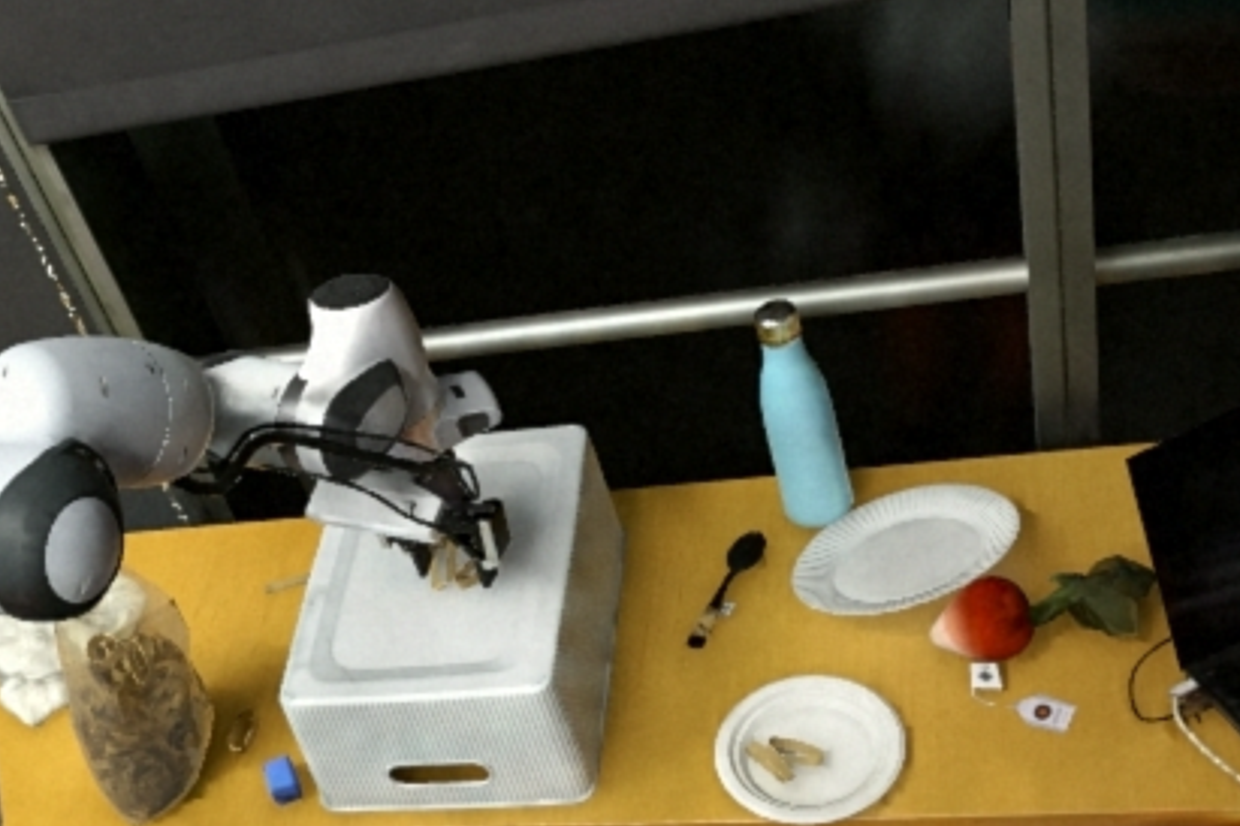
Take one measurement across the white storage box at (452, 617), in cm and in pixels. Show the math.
True size ≈ 33.0 cm
Edges: (298, 617), (617, 617)
Apparent size = 617 - 298 = 319 px
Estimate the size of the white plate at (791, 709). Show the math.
True size ≈ 17.2 cm
Edges: (715, 749), (905, 749)
Apparent size = 905 - 715 = 190 px
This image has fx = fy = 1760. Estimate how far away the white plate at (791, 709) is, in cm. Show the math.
Depth = focal length × true size / apparent size = 1760 × 17.2 / 190 = 159.3 cm
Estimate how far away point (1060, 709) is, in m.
1.59
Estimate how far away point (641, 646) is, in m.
1.80
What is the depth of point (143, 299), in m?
2.01
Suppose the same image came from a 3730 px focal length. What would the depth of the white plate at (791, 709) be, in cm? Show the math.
Depth = focal length × true size / apparent size = 3730 × 17.2 / 190 = 337.7 cm
